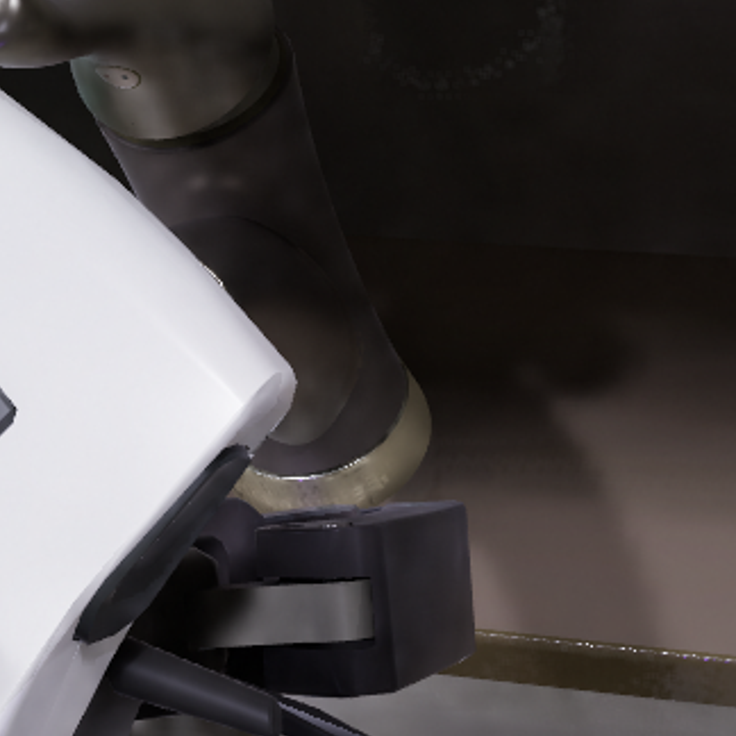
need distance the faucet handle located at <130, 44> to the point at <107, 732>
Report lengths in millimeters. about 268 millimeters
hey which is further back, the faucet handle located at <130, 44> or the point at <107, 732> the faucet handle located at <130, 44>
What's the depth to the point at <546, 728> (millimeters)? about 835 millimeters
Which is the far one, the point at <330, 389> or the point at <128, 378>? the point at <330, 389>
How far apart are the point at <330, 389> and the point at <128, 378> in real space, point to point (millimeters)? about 400 millimeters
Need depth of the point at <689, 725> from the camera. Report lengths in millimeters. about 814 millimeters
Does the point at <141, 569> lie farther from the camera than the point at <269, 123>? no
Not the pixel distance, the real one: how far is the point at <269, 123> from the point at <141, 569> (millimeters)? about 344 millimeters
